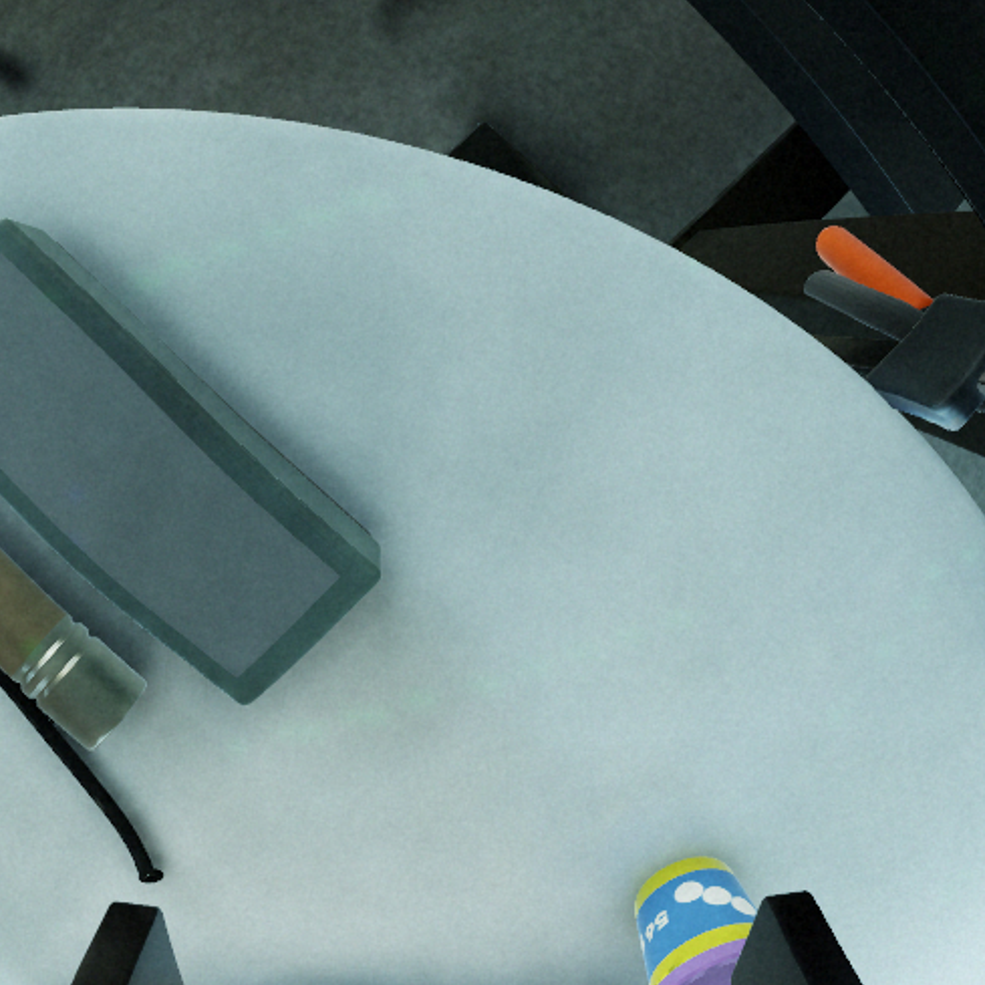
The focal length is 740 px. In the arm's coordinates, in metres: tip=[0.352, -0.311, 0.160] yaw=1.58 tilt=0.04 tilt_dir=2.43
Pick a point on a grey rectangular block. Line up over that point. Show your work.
Grey rectangular block: pixel (135, 428)
Going straight down, the gripper lands at: (430, 619)
Gap right in the image ≈ -0.066 m
Gap up in the image ≈ 0.058 m
Image right, in the arm's axes = (cos(yaw), sin(yaw)) = (cos(1.58), sin(1.58)) = (-0.009, 1.000)
Image up, in the arm's axes = (-sin(yaw), cos(yaw)) = (-1.000, -0.009)
Move = gap right * image right + gap up * image up = -0.066 * (-0.009, 1.000) + 0.058 * (-1.000, -0.009) = (-0.057, -0.067) m
Target = tip + move = (0.352, -0.311) + (-0.057, -0.067) = (0.295, -0.378) m
Length of the move = sqrt((-0.057)^2 + (-0.067)^2) = 0.088 m
Lined up to begin with (within 0.02 m)? 0.088 >= 0.02, so no
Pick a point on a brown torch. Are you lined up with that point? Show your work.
Brown torch: pixel (33, 625)
Going straight down, the gripper lands at: (430, 619)
Gap right in the image ≈ -0.106 m
Gap up in the image ≈ 0.004 m
Image right, in the arm's axes = (cos(yaw), sin(yaw)) = (cos(1.58), sin(1.58)) = (-0.009, 1.000)
Image up, in the arm's axes = (-sin(yaw), cos(yaw)) = (-1.000, -0.009)
Move = gap right * image right + gap up * image up = -0.106 * (-0.009, 1.000) + 0.004 * (-1.000, -0.009) = (-0.003, -0.106) m
Target = tip + move = (0.352, -0.311) + (-0.003, -0.106) = (0.349, -0.417) m
Length of the move = sqrt((-0.003)^2 + (-0.106)^2) = 0.106 m
Lined up (within 0.02 m)? 0.106 >= 0.02, so no
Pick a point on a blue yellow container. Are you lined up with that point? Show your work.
Blue yellow container: pixel (689, 891)
Going straight down, the gripper lands at: (430, 619)
Gap right in the image ≈ 0.086 m
Gap up in the image ≈ -0.098 m
Image right, in the arm's axes = (cos(yaw), sin(yaw)) = (cos(1.58), sin(1.58)) = (-0.009, 1.000)
Image up, in the arm's axes = (-sin(yaw), cos(yaw)) = (-1.000, -0.009)
Move = gap right * image right + gap up * image up = 0.086 * (-0.009, 1.000) + (-0.098) * (-1.000, -0.009) = (0.097, 0.087) m
Target = tip + move = (0.352, -0.311) + (0.097, 0.087) = (0.449, -0.224) m
Length of the move = sqrt(0.097^2 + 0.087^2) = 0.130 m
Lined up (within 0.02 m)? 0.130 >= 0.02, so no
